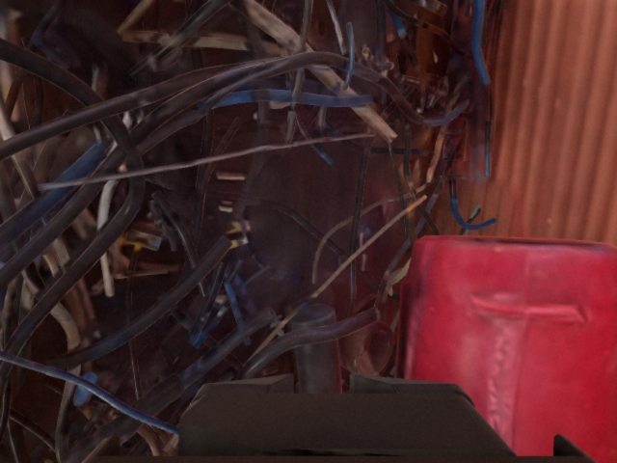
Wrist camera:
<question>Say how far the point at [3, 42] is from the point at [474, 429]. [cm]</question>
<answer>11.7</answer>
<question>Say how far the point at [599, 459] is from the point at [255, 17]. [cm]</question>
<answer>19.0</answer>
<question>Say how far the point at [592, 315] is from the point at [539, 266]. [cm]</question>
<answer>2.2</answer>
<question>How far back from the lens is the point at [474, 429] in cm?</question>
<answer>7.3</answer>
